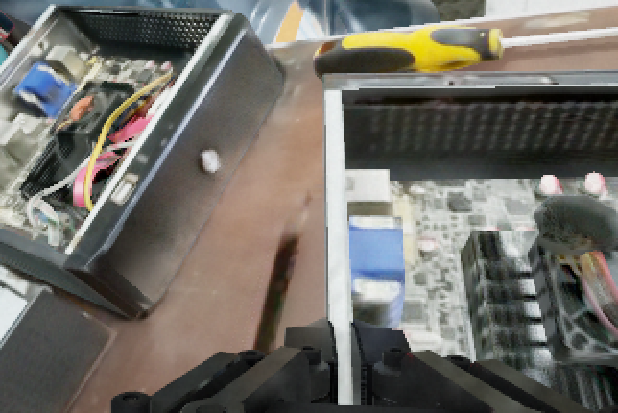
[request] Is the separation between the yellow-black screwdriver located at (428, 43) and the tool tip below 0.51 metres?
[reply] yep
